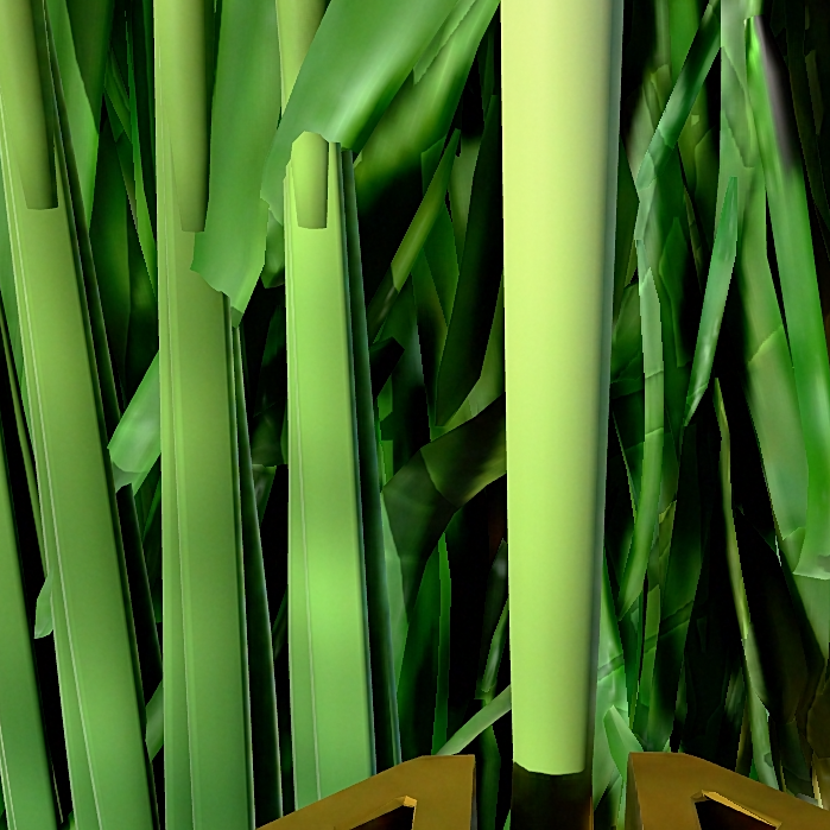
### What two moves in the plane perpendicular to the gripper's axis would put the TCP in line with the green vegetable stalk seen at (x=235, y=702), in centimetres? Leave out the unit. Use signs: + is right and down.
(-3.7, 4.0)

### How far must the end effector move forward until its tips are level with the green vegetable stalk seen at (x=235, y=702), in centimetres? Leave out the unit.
5.1

